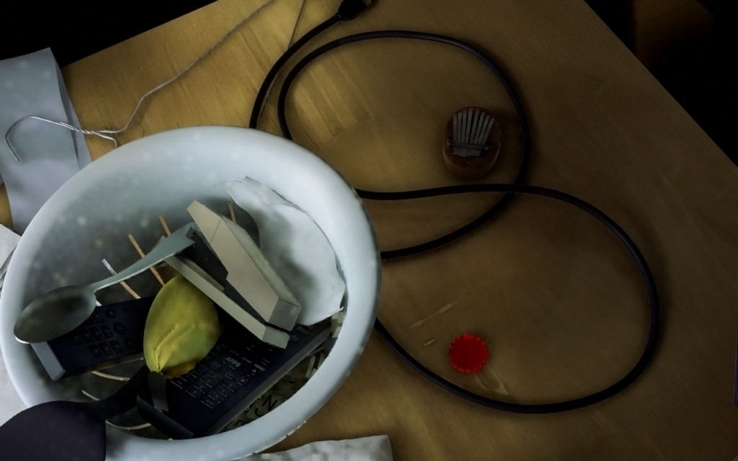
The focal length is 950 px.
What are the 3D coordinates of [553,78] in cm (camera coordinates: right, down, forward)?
(17.9, -14.8, 92.2)

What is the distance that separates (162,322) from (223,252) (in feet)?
0.24

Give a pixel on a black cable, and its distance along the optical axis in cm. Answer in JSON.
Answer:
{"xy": [655, 318], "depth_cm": 77.5}

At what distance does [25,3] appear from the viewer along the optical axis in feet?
6.77

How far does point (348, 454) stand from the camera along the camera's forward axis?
73.2cm

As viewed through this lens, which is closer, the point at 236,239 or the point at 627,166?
the point at 236,239

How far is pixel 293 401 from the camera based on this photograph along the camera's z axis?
608mm

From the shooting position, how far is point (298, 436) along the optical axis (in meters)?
0.76

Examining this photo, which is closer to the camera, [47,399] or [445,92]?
[47,399]

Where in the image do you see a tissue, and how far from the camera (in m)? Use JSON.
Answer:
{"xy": [293, 227], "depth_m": 0.748}

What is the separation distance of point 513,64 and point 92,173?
433 mm

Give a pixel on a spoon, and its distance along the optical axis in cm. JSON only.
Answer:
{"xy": [74, 303], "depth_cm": 64.8}

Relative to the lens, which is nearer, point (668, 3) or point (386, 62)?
point (386, 62)

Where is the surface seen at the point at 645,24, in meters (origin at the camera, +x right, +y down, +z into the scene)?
(0.558, -0.417, 1.913)

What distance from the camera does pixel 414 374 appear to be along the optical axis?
2.546 feet

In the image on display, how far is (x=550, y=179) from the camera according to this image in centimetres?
86.3

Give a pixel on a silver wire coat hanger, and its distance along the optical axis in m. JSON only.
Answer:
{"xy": [67, 125], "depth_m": 0.916}

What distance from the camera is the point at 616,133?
883 millimetres

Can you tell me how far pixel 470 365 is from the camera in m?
0.77

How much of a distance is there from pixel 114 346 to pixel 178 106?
33.7 centimetres

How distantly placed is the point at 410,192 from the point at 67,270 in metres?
0.30
